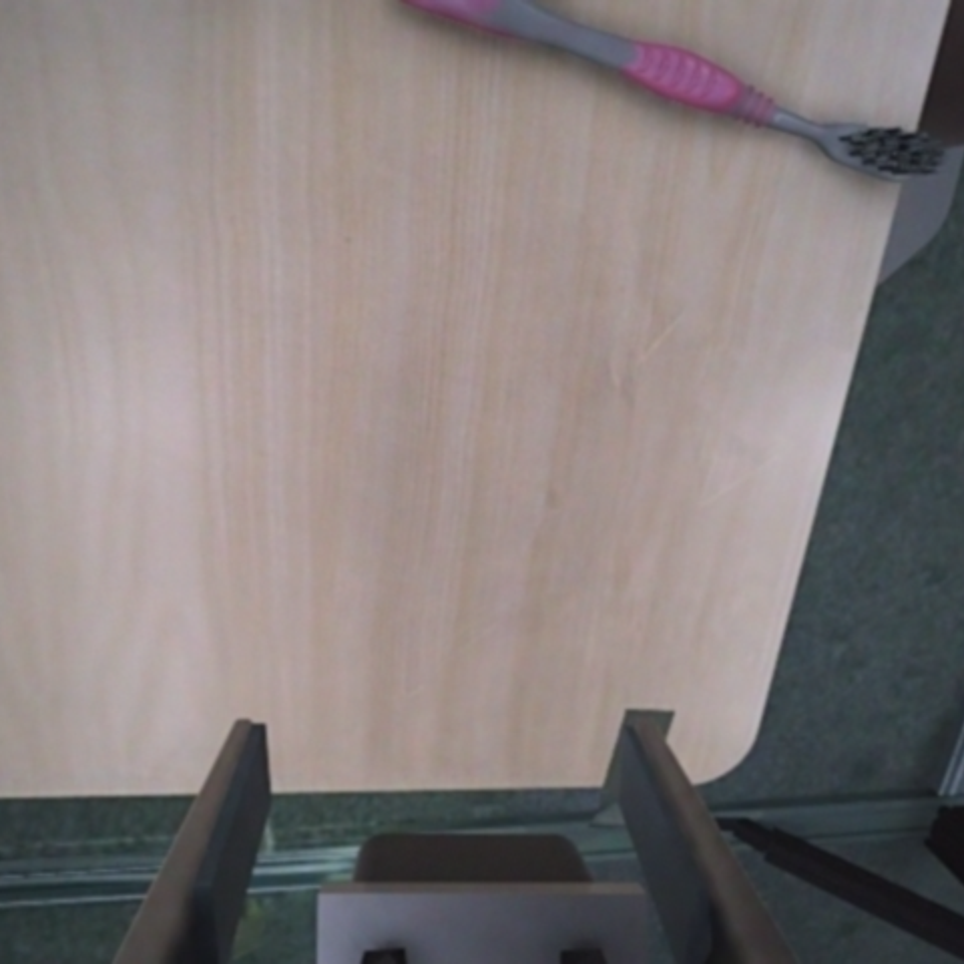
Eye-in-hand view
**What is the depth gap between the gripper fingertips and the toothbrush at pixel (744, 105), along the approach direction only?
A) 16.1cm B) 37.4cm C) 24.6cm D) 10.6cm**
D

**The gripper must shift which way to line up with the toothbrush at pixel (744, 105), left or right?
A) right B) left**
A

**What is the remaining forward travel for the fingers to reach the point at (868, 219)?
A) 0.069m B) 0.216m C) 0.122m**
C

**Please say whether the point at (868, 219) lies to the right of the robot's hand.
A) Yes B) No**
A

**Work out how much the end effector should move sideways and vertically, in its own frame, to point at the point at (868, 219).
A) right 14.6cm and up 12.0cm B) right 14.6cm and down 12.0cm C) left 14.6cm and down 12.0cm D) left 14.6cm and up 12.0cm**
A

